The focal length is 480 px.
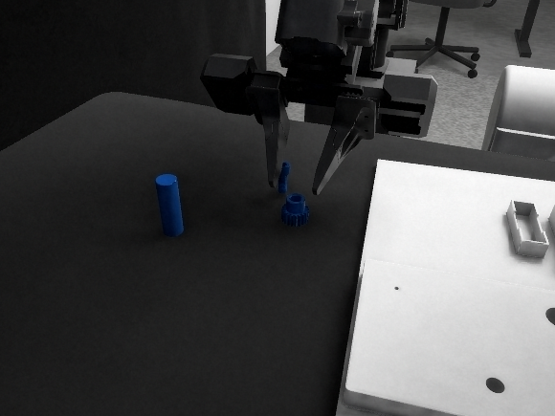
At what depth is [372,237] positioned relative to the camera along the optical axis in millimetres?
371

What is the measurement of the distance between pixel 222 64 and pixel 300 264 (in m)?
0.17

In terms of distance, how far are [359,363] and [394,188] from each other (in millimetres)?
205

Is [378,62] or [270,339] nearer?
[270,339]

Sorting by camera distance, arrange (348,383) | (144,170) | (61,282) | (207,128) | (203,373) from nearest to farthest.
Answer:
(348,383) < (203,373) < (61,282) < (144,170) < (207,128)

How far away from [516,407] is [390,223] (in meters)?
0.17

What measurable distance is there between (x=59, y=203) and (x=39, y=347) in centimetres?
16.0

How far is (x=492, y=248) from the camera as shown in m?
0.36

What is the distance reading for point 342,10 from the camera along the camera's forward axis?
1.058 ft

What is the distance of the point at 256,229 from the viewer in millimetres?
389

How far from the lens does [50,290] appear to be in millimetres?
330

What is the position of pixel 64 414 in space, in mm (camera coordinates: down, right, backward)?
(110, -114, -256)

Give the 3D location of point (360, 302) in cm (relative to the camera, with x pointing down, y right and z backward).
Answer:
(5.8, 5.1, -29.7)

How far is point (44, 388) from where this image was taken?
0.880 ft

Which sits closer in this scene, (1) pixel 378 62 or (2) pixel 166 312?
(2) pixel 166 312

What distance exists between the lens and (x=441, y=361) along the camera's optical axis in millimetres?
263

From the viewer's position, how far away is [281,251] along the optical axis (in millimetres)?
367
